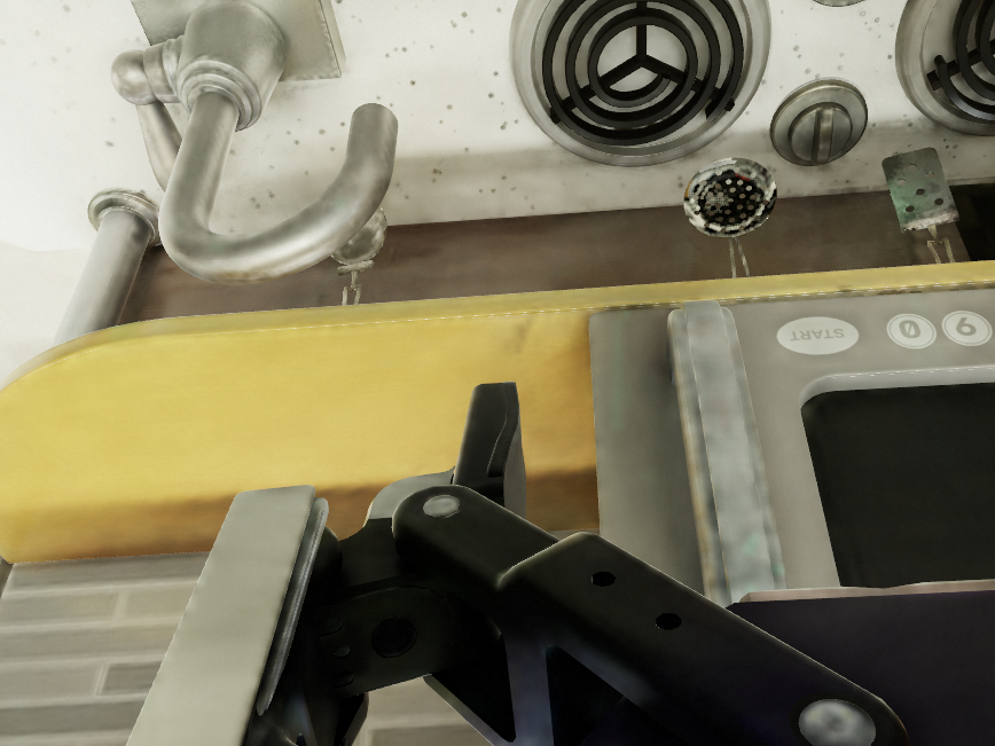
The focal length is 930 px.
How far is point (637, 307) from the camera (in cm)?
29.5
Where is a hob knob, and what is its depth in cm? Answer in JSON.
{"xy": [825, 120], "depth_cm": 50.3}
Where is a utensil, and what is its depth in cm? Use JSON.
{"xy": [711, 179], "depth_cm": 47.9}
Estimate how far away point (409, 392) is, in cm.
32.4
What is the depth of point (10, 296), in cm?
136.5
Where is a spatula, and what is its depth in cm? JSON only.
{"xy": [927, 219], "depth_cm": 45.8}
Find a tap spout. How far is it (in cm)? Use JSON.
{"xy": [375, 138], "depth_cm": 36.2}
